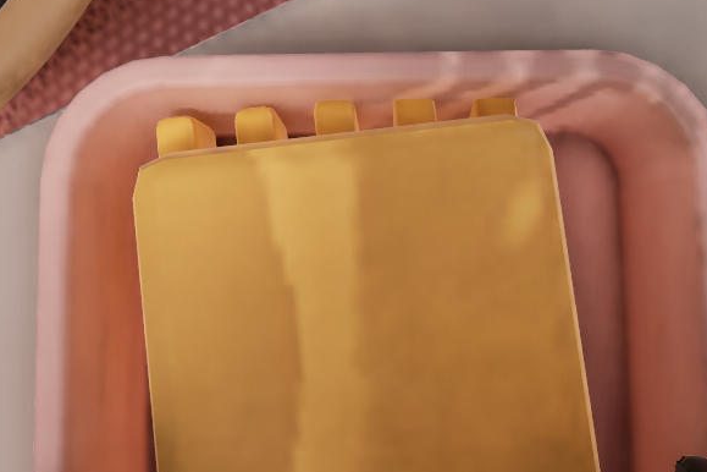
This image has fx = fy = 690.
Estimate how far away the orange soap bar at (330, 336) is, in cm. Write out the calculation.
True size ≈ 6.4 cm
Opposite edges: (146, 353), (577, 314)
Size in pixels = √((577 - 146)² + (353 - 314)²) = 433 px
Depth = focal length · true size / size in pixels = 690 · 6.4 / 433 = 10.2 cm
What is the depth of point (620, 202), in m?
0.129
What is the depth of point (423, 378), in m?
0.101
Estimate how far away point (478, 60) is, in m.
0.109
